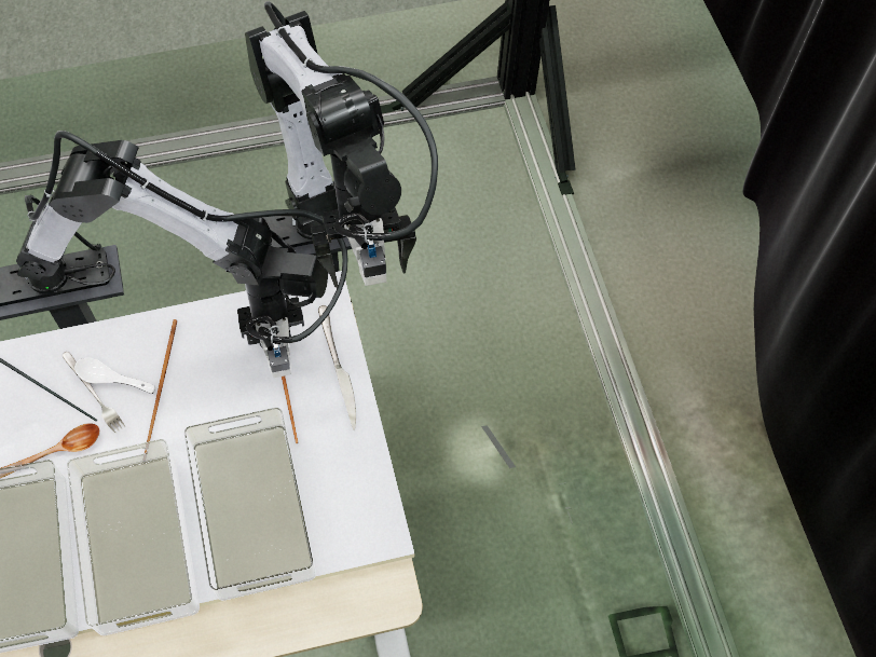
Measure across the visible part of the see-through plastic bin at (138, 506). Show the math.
Physical span ≈ 16.1 cm
Edge pixels: (76, 546), (186, 528)
Span in pixels = √((186 - 76)² + (546 - 528)²) = 111 px
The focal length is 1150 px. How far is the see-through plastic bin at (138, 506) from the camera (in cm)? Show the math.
Distance from the camera = focal length · physical span / span in pixels = 1150 · 16.1 / 111 = 166.8 cm
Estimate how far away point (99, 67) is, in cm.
297.6
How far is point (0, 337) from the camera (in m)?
2.629
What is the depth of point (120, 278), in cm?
196.6
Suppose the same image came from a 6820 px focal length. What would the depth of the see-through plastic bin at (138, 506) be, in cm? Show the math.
Distance from the camera = focal length · physical span / span in pixels = 6820 · 16.1 / 111 = 989.2 cm
